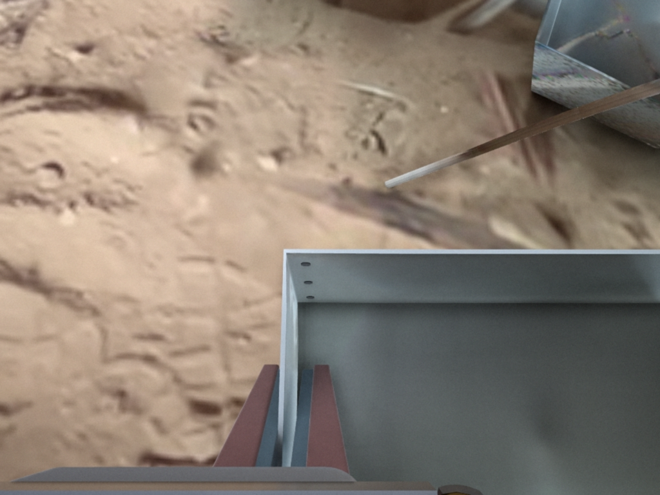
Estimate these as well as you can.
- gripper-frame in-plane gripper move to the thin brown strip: Right by 9.8 cm; up by 8.1 cm.
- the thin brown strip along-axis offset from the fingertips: 6.9 cm.
